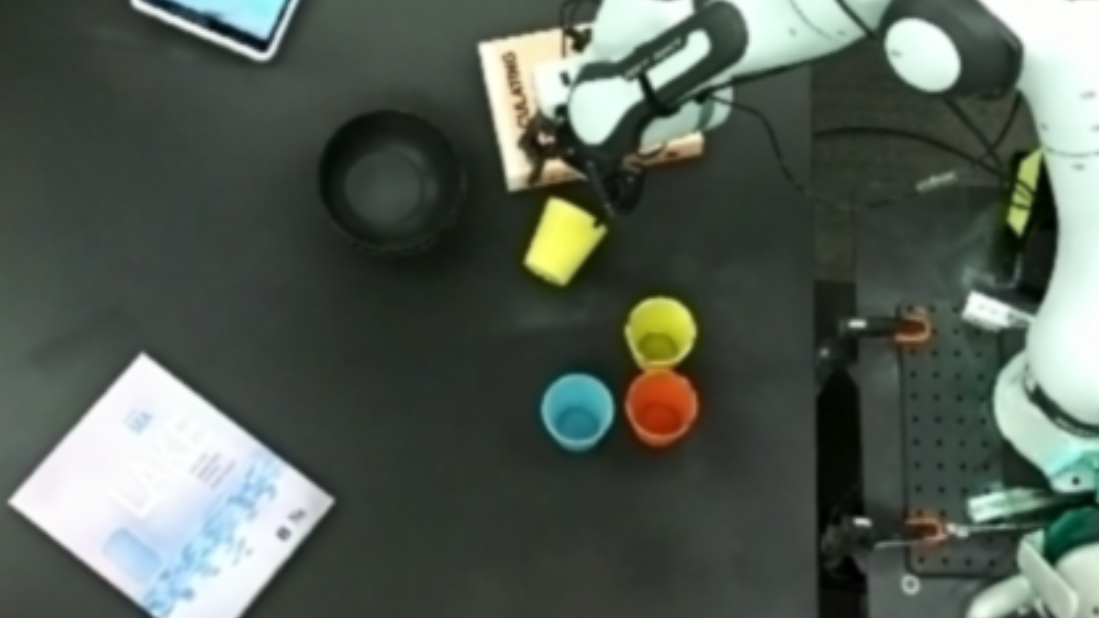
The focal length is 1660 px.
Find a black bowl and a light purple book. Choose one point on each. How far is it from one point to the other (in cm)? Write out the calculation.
Black bowl: pixel (399, 192), depth ≈ 199.8 cm
Light purple book: pixel (192, 490), depth ≈ 185.1 cm
Gap across the image ≈ 38.7 cm
Depth gap = 199.8 − 185.1 = 14.7 cm
Distance = √(gap across the image² + depth gap²) = √(38.7² + 14.7²) = 41.4 cm
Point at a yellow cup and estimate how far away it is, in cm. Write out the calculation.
Pixel: (563, 239)
Edges: (538, 274), (582, 209)
Span in pixels = √((582 − 538)² + (274 − 209)²) = 78 px
Physical span ≈ 9.2 cm
Depth = focal length × physical span / span in pixels = 1660 × 9.2 / 78 = 195.8 cm
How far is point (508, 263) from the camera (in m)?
1.993
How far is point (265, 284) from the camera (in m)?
1.970
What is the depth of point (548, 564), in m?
1.846
